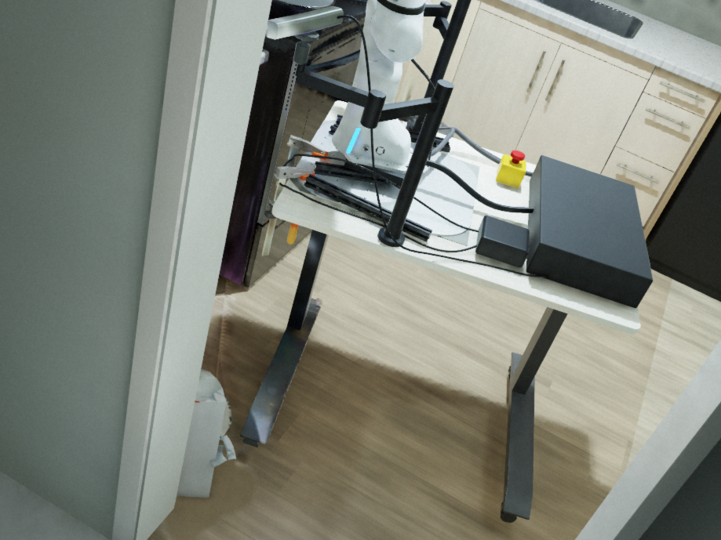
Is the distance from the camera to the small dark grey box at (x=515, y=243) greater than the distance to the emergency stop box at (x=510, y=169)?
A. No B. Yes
A
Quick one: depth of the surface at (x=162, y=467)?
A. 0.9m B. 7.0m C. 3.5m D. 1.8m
D
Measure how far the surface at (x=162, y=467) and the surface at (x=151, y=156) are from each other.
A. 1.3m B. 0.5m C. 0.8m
C
